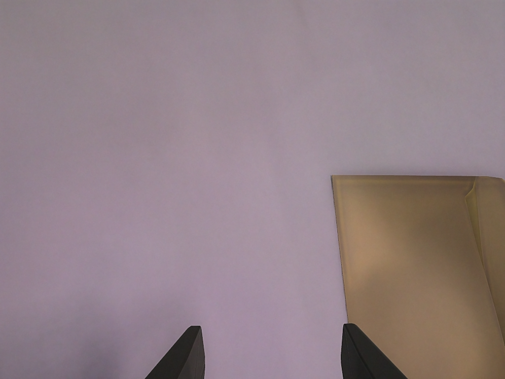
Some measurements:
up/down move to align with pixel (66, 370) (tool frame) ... 63 mm down
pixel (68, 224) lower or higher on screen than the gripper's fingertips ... higher
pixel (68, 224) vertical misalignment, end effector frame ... 12 mm down
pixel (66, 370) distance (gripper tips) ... 116 mm
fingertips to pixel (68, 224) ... 126 mm
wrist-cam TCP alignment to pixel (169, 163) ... 53 mm left, 6 mm up
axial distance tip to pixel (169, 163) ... 117 mm
